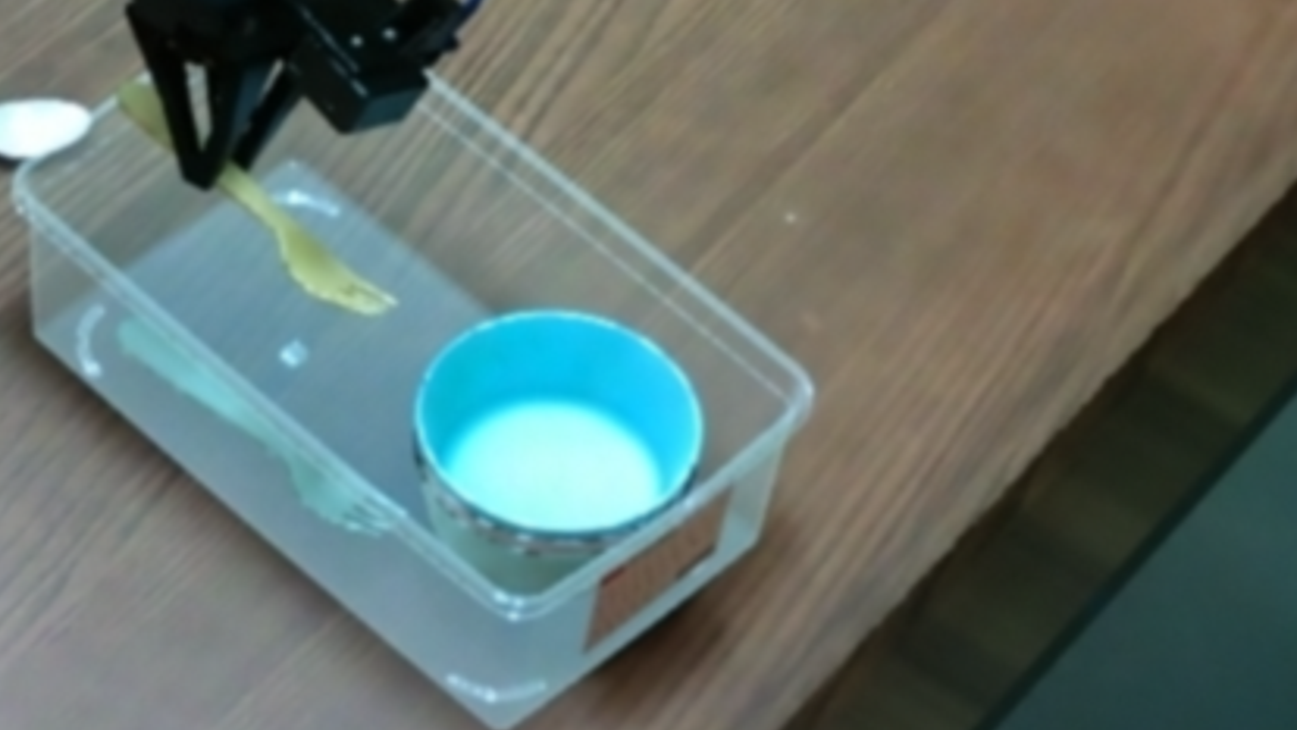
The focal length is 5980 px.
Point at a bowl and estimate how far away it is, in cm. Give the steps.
Location: (534, 402)
Endpoints: (416, 427), (701, 427)
Apparent size = 701 - 416 = 285 px
Physical size ≈ 11.8 cm
Distance = focal length × physical size / apparent size = 5980 × 11.8 / 285 = 247.6 cm
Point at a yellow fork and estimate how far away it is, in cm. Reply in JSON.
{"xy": [317, 271], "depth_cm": 245.3}
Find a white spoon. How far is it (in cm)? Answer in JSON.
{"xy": [29, 136], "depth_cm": 265.0}
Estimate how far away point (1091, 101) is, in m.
2.717
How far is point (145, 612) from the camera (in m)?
2.479
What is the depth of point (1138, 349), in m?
2.618
